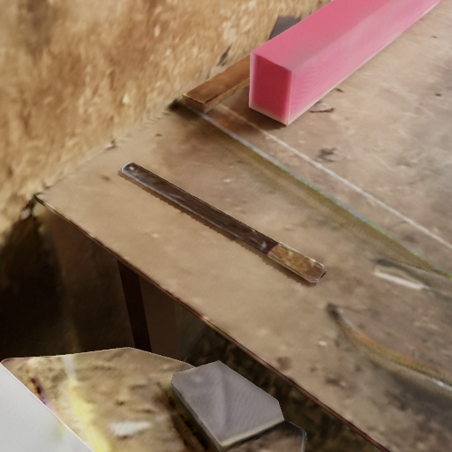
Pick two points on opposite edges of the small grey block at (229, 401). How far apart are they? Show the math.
Actual size ≈ 8.9 cm
Edge pixels: (202, 365), (258, 438)
Apparent size = √((258 - 202)² + (438 - 365)²) = 92 px
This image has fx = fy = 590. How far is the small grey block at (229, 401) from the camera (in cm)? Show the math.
Distance from the camera = focal length · actual size / apparent size = 590 · 8.9 / 92 = 57.1 cm
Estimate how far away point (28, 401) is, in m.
0.553
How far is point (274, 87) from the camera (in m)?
0.808
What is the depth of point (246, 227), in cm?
68.9
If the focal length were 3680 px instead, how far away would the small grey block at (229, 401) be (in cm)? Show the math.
Distance from the camera = focal length · actual size / apparent size = 3680 · 8.9 / 92 = 356.0 cm
